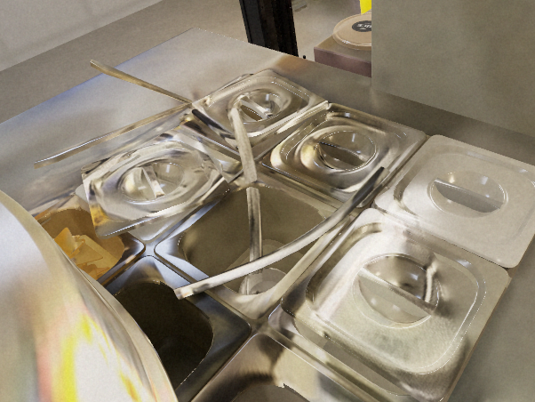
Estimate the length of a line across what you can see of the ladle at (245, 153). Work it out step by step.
Real size ~ 9.9 cm
Edges: (233, 108), (253, 182)
Size in pixels = sqrt((253 - 233)**2 + (182 - 108)**2) = 77 px
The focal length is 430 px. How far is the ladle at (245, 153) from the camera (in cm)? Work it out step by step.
Distance from the camera = focal length * real size / size in pixels = 430 * 9.9 / 77 = 55.3 cm
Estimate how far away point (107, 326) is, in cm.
25.1
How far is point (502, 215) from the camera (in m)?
0.459
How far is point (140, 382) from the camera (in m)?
0.264
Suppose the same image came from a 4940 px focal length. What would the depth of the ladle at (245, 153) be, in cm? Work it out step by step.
Distance from the camera = focal length * real size / size in pixels = 4940 * 9.9 / 77 = 635.1 cm
